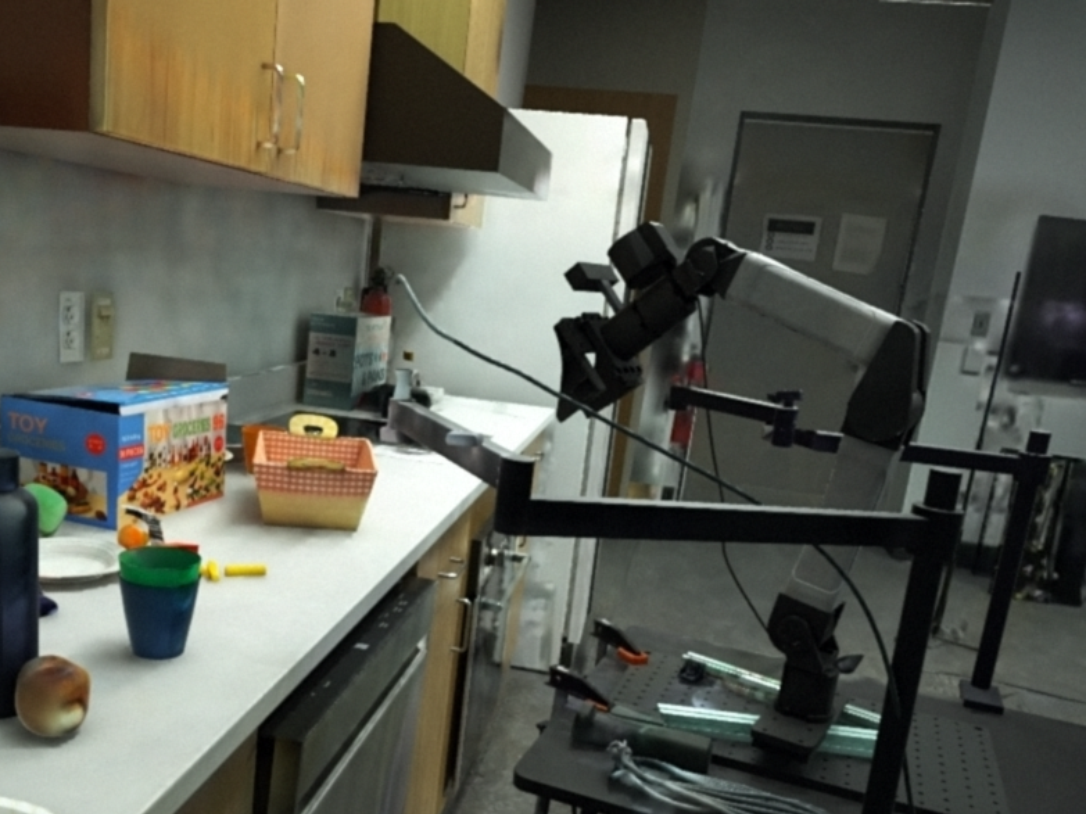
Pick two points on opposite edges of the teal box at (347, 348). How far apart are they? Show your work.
True span ≈ 26.2 cm
Edges: (342, 410), (351, 312)
Span in the image = √((351 − 342)² + (410 − 312)²) = 98 px
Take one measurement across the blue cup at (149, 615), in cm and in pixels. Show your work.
True span ≈ 6.4 cm
Edges: (125, 614), (192, 617)
Span in the image = √((192 − 125)² + (617 − 614)²) = 67 px
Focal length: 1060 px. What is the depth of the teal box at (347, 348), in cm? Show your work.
Depth = focal length × true span / span in the image = 1060 × 26.2 / 98 = 283.4 cm
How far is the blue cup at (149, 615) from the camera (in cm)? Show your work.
Depth = focal length × true span / span in the image = 1060 × 6.4 / 67 = 101.3 cm
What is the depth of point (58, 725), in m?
0.842
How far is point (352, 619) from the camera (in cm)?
124.6
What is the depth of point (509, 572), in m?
2.640
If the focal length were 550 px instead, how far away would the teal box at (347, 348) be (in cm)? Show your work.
Depth = focal length × true span / span in the image = 550 × 26.2 / 98 = 147.0 cm
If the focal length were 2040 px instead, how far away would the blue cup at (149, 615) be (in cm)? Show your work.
Depth = focal length × true span / span in the image = 2040 × 6.4 / 67 = 194.9 cm
